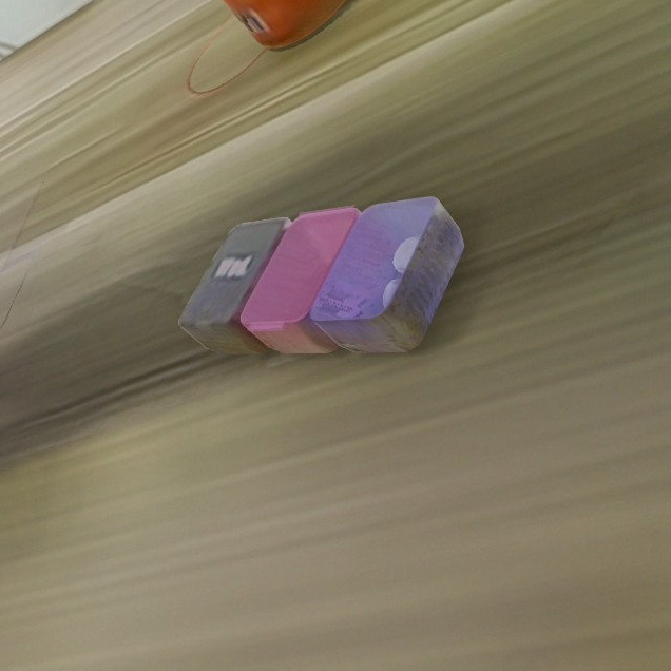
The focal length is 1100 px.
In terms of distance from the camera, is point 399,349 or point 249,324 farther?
point 249,324

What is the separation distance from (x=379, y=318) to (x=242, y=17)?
22.1 cm

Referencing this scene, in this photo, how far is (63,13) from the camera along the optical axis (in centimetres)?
68.6

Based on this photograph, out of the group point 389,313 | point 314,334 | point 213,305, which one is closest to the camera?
point 389,313

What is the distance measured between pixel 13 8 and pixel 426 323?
1.658ft

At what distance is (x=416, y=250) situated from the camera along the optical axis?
10.99 inches

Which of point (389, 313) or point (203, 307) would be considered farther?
point (203, 307)

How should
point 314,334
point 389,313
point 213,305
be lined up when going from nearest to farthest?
point 389,313
point 314,334
point 213,305

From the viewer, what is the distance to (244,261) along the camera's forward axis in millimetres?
328

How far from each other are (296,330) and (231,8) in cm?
20.4

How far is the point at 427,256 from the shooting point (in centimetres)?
28.2

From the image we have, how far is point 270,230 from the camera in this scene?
12.96 inches

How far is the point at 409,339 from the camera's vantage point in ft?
0.912

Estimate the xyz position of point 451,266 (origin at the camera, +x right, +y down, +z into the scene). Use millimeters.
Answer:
(30, -18, 290)

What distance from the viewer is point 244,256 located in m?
0.329

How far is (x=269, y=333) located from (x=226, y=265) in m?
0.037

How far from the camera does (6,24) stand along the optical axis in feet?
2.292

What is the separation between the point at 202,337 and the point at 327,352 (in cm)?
4.5

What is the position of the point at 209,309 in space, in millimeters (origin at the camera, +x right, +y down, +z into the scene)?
(-37, -8, 322)

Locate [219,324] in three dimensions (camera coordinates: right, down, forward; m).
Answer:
(-0.033, -0.003, 0.314)

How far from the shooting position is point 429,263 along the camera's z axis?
0.282m

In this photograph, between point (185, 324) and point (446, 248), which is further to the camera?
point (185, 324)

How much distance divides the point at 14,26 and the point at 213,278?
44.1 centimetres
